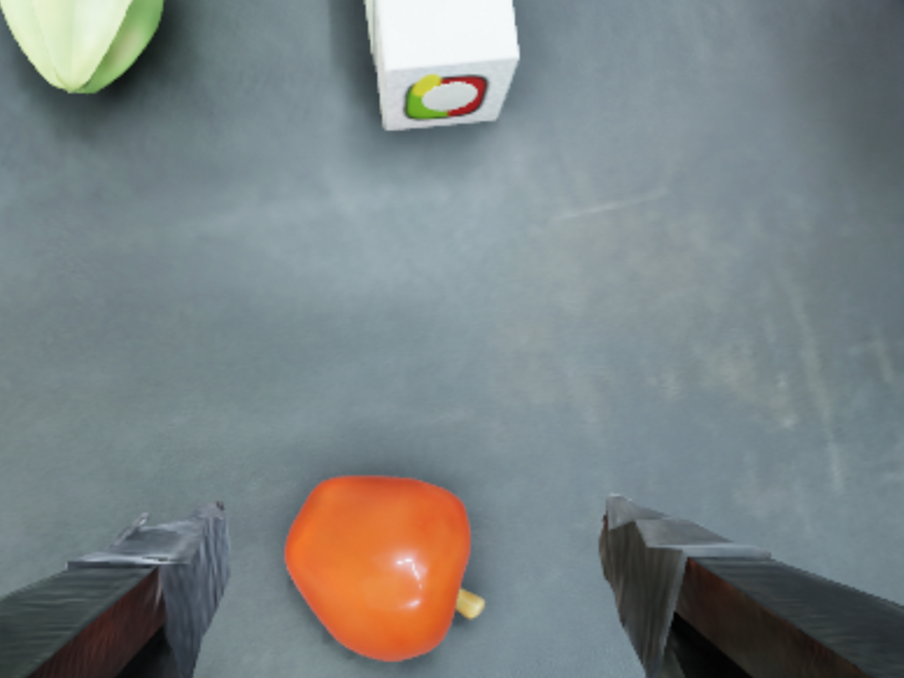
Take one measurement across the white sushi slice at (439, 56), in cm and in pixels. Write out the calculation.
Actual size ≈ 3.7 cm
Edges: (377, 62), (516, 49)
Size in pixels = √((516 - 377)² + (62 - 49)²) = 140 px
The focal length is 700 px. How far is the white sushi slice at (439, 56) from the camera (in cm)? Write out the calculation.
Depth = focal length × actual size / size in pixels = 700 × 3.7 / 140 = 18.5 cm
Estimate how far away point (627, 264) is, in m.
0.223
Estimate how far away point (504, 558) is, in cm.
21.5
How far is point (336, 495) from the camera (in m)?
0.203
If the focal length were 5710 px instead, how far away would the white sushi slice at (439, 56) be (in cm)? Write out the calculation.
Depth = focal length × actual size / size in pixels = 5710 × 3.7 / 140 = 150.9 cm
